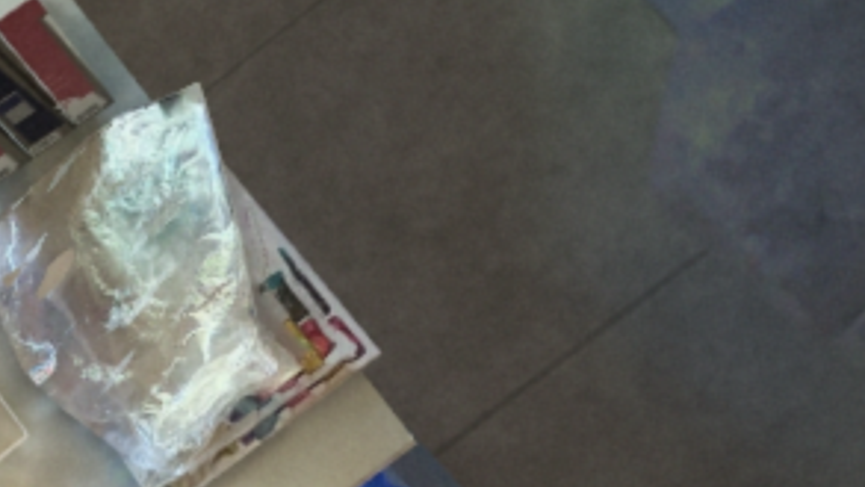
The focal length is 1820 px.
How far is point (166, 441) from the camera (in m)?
1.093
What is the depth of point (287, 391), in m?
1.102
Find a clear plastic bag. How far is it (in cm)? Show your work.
Pixel: (131, 361)
Endpoints: (17, 355), (244, 251)
Size in the image = √((244 - 17)² + (355 - 251)²) = 250 px
Real size ≈ 15.7 cm
Distance from the camera = focal length × real size / size in the image = 1820 × 15.7 / 250 = 114.3 cm
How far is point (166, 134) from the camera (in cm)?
114.3
